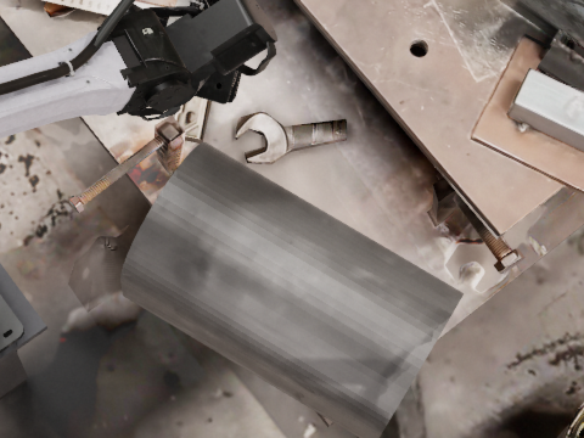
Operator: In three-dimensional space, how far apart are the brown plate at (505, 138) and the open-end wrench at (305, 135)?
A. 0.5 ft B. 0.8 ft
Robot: B
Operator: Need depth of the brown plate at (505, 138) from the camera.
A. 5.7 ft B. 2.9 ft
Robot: A
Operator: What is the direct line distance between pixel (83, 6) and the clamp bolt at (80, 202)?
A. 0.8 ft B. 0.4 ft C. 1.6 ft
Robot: A
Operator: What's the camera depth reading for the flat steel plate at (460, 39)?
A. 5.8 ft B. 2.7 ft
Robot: A
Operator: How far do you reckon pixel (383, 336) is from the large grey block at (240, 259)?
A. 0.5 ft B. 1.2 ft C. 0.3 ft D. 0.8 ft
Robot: A
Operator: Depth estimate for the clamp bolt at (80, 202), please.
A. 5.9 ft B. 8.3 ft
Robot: A
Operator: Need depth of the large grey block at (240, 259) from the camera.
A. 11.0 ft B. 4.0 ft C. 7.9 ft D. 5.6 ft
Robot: D
